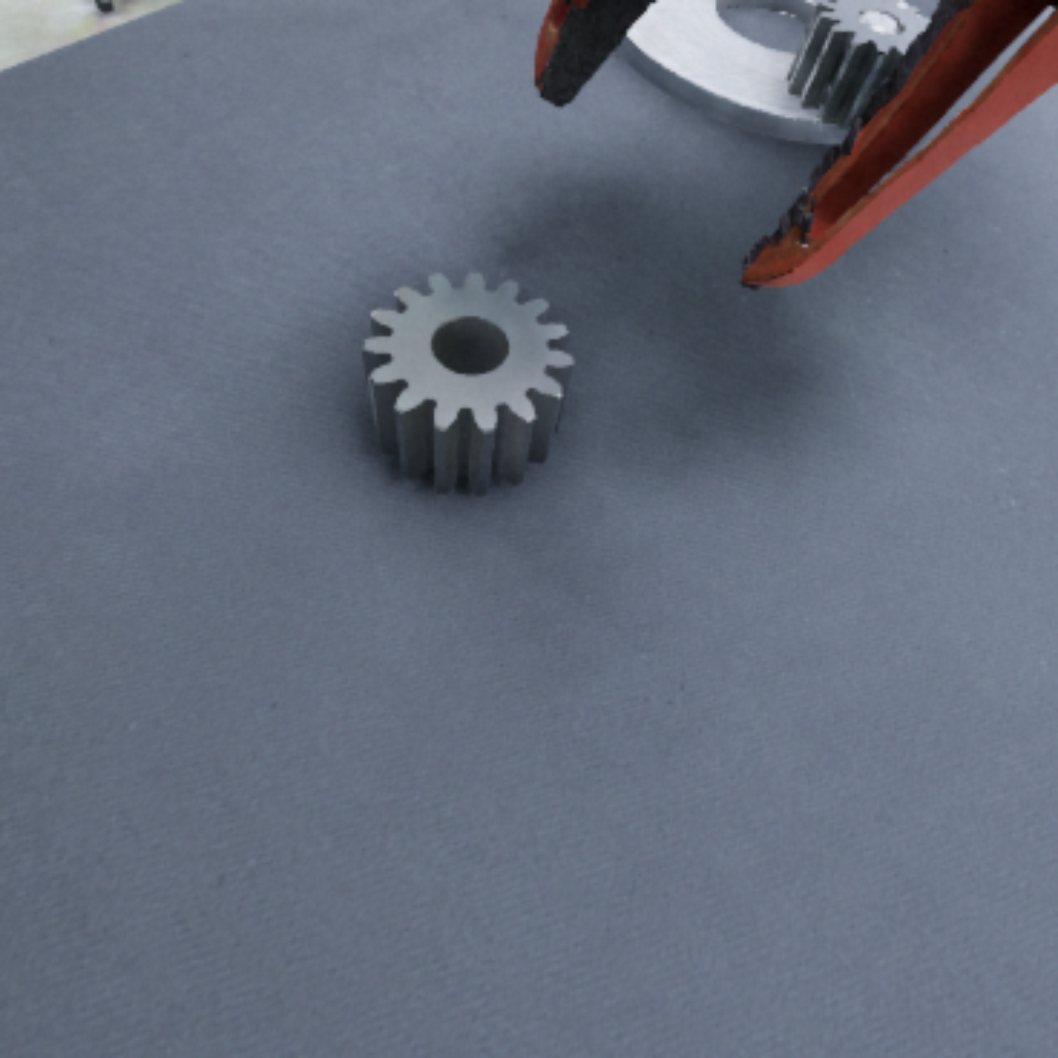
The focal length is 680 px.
- the silver gear at [441, 375] breadth: 40 millimeters
- estimated depth of the silver gear at [441, 375]: 132 millimeters
